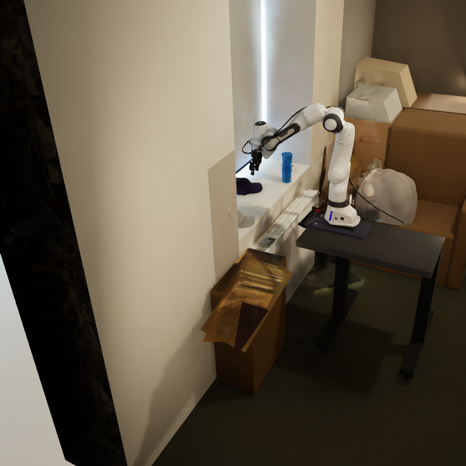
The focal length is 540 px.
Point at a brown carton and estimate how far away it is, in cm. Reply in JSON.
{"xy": [244, 367], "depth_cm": 326.9}
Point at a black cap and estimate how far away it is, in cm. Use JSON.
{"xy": [242, 185], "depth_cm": 383.1}
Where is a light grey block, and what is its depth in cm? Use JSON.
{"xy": [378, 102], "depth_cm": 432.6}
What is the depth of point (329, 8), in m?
3.874
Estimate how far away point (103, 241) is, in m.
2.178
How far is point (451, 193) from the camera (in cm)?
436.0
